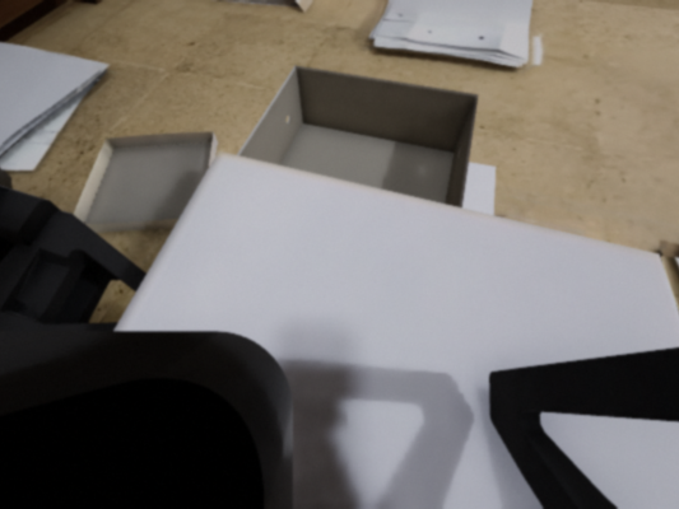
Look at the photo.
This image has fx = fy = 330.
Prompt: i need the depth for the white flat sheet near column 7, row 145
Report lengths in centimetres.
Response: 58.7 centimetres

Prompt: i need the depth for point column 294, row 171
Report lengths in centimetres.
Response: 14.9 centimetres

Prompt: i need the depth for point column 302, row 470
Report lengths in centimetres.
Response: 9.3 centimetres

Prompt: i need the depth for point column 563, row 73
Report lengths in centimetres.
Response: 73.1 centimetres

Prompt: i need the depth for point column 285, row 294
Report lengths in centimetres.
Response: 11.9 centimetres

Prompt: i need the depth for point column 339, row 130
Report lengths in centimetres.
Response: 41.2 centimetres

